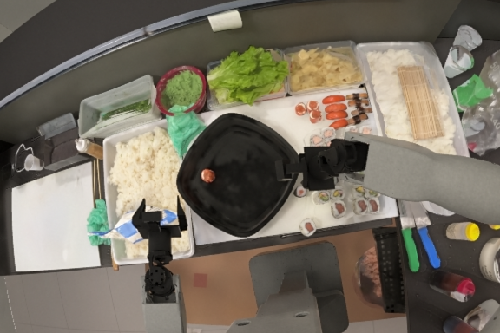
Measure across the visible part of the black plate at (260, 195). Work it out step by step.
Real size ~ 31.2 cm
Edge pixels: (204, 220), (270, 128)
Apparent size = sqrt((270 - 204)**2 + (220 - 128)**2) = 113 px
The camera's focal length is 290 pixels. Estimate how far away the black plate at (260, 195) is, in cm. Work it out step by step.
Depth = focal length * real size / apparent size = 290 * 31.2 / 113 = 80.1 cm
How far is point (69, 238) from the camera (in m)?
0.946
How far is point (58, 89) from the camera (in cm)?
76.9
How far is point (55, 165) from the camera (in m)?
0.922
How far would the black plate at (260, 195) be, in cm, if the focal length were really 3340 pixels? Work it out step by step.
Depth = focal length * real size / apparent size = 3340 * 31.2 / 113 = 922.2 cm
